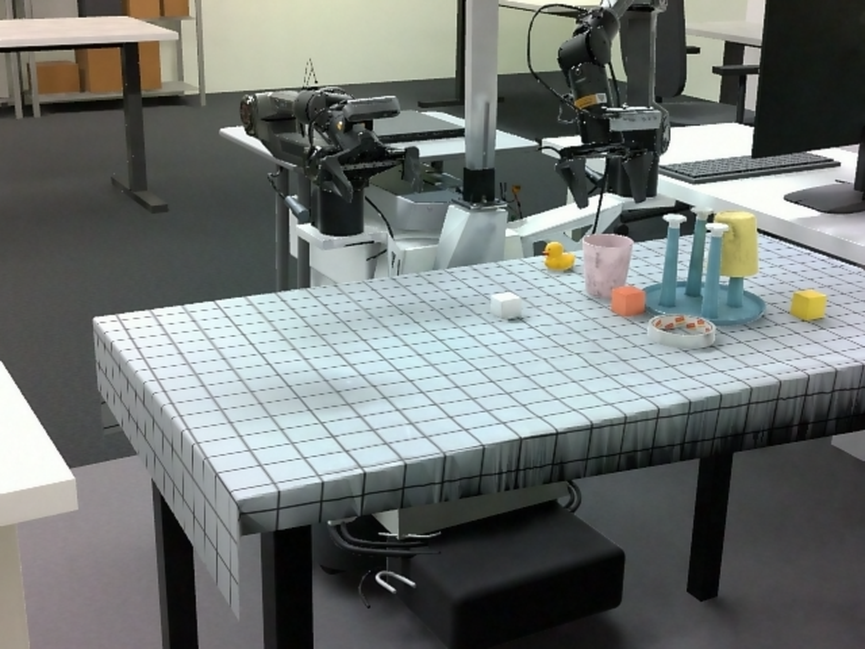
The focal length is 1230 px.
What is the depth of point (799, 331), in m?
1.702
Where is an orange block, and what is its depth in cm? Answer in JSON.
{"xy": [630, 299], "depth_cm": 173.8}
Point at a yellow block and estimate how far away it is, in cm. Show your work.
Pixel: (806, 306)
Opposite edges: (792, 302), (824, 307)
Size in pixels = sqrt((824 - 792)^2 + (307 - 302)^2) = 32 px
True size: about 4.5 cm
Distance = focal length * true size / size in pixels = 1230 * 4.5 / 32 = 173.0 cm
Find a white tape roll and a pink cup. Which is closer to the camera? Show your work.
White tape roll: pixel (662, 335), depth: about 163.8 cm
Pink cup: pixel (603, 272), depth: about 180.3 cm
Compare the depths: 163.8 < 180.3
Closer: white tape roll
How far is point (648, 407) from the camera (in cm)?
143.8
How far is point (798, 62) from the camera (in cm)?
221.7
